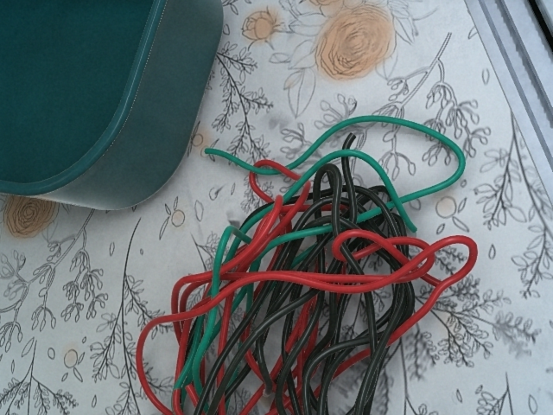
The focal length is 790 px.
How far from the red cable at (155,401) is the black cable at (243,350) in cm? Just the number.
7.7

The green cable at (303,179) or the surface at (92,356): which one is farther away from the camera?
surface at (92,356)

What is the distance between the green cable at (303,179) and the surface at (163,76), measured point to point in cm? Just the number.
9.0

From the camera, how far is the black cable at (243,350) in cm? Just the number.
29.5

